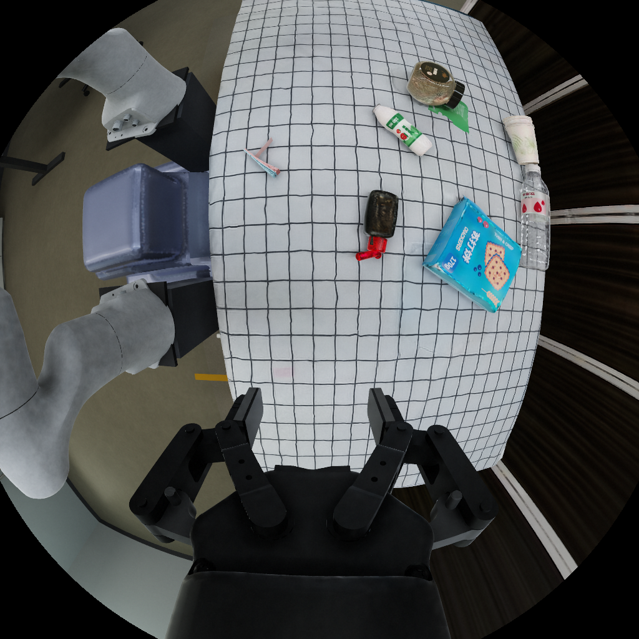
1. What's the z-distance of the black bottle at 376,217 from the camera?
34.6 centimetres
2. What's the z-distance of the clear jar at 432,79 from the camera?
24.4 centimetres
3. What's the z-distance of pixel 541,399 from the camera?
64.3 centimetres
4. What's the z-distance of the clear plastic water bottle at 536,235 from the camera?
32.1 centimetres
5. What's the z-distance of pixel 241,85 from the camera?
30.8 centimetres
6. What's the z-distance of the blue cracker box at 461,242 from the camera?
33.9 centimetres
